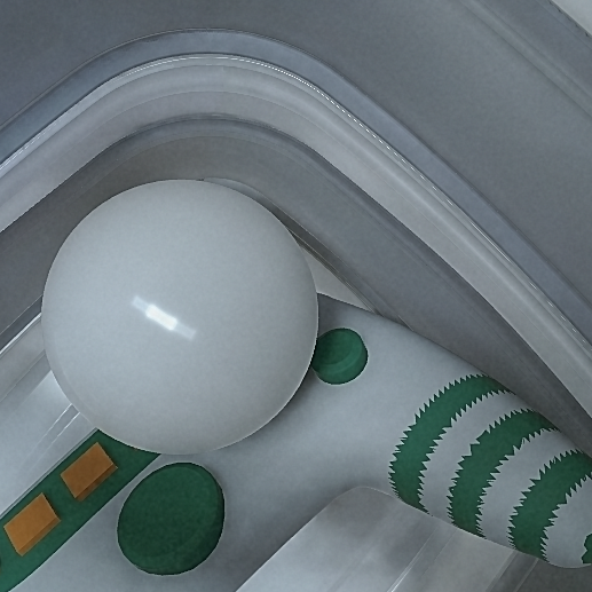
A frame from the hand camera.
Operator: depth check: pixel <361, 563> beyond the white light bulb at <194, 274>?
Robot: Yes.
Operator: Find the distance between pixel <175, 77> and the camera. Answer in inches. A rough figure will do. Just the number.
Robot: 6
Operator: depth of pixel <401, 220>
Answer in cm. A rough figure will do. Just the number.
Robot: 18
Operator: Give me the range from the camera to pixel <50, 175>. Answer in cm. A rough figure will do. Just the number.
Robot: 17
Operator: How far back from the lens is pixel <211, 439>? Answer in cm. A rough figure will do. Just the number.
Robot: 17
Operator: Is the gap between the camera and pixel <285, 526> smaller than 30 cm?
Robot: Yes.
